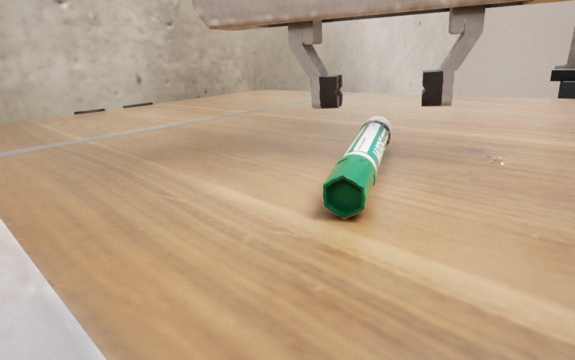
Input: Give me the range from the camera to point (123, 46). Tell me briefly.
Output: It's 54.8 cm away.
Input: Estimate the depth separation of point (443, 32) relative to point (521, 314). Tell me briefly.
Output: The gap is 110.4 cm.
Input: depth from camera for point (415, 154)
Tell me briefly.
Output: 21.8 cm, roughly.
Input: Where along the depth axis is point (383, 302), counting from the camera? Tell me briefly.
Output: Around 9.1 cm.
Input: Next: point (297, 75) or point (553, 74), which is closer to the camera? Tell me briefly.
Output: Point (553, 74) is the nearer one.
